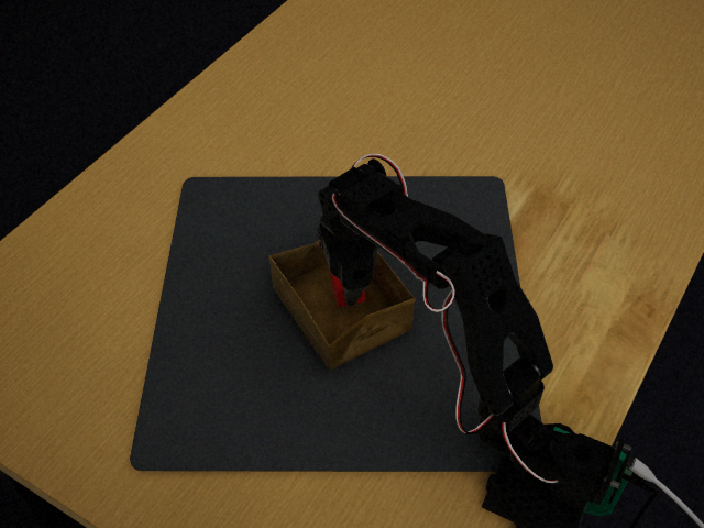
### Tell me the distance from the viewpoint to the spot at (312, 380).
Approximately 0.85 m.

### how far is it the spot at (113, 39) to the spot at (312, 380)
Approximately 1.94 m.

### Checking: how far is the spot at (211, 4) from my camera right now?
Approximately 2.61 m.

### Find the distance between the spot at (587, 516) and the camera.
Approximately 1.54 m.

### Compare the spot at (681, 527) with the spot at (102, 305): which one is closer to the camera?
The spot at (102, 305).

